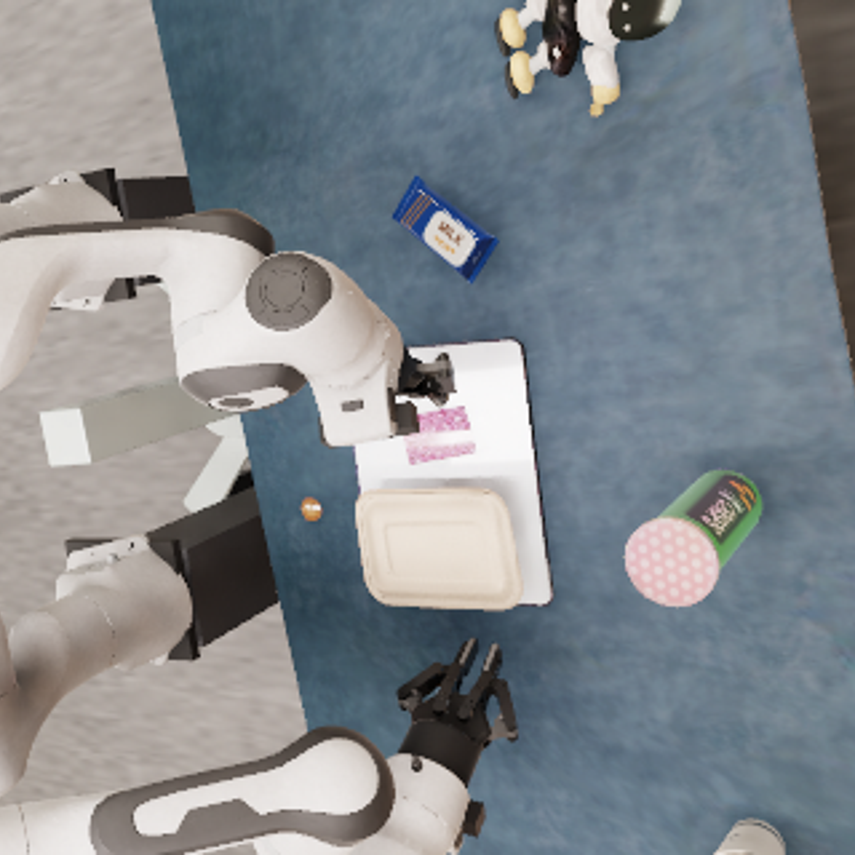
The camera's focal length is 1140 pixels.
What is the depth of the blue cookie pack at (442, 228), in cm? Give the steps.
True size ≈ 12.0 cm
Edge pixels: (403, 198), (486, 263)
Apparent size = √((486 - 403)² + (263 - 198)²) = 105 px
Depth = focal length × true size / apparent size = 1140 × 12.0 / 105 = 130.3 cm
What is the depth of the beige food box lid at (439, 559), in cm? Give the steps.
True size ≈ 13.4 cm
Edge pixels: (439, 491), (439, 606)
Apparent size = 606 - 491 = 115 px
Depth = focal length × true size / apparent size = 1140 × 13.4 / 115 = 132.8 cm
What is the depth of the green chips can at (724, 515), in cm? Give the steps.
True size ≈ 6.7 cm
Edge pixels: (689, 486), (747, 534)
Apparent size = √((747 - 689)² + (534 - 486)²) = 75 px
Depth = focal length × true size / apparent size = 1140 × 6.7 / 75 = 101.8 cm
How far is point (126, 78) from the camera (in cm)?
234.2
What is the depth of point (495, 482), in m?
1.277
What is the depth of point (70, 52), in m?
2.407
